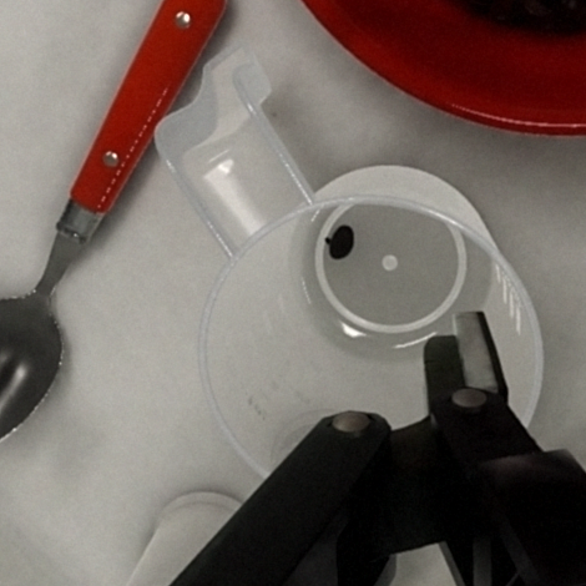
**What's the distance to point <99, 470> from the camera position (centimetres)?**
I'd say 31.0 centimeters.

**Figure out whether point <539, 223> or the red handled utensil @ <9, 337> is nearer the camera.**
Point <539, 223>.

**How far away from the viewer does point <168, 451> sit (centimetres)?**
I'd say 30.1 centimeters.

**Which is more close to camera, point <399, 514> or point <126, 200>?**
I'd say point <399, 514>.

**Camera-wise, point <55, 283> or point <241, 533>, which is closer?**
Should be point <241, 533>.

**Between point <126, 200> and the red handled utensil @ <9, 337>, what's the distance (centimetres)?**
Roughly 7.1 centimeters in a straight line.

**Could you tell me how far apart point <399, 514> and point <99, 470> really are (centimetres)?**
21.8 centimeters or so.

